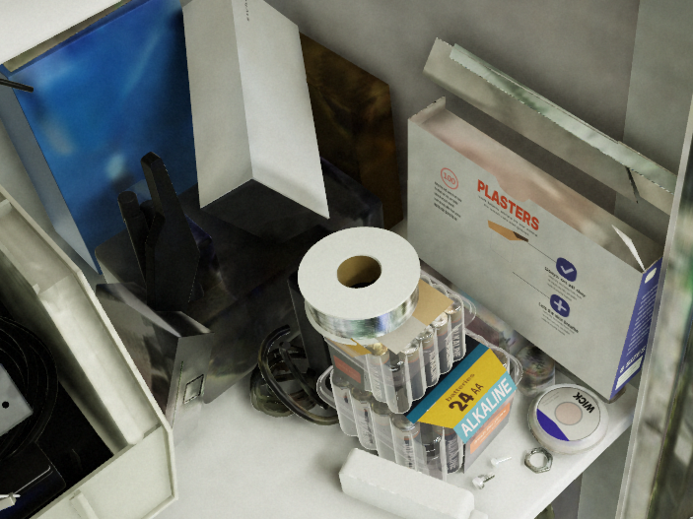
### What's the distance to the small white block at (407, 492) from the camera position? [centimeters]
Approximately 49.4 centimetres.

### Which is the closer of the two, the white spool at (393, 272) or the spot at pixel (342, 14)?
The closer one is the white spool at (393, 272).

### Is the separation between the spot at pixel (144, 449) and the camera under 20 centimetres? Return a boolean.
false

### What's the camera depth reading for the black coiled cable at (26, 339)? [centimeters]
It's 49.0 centimetres away.

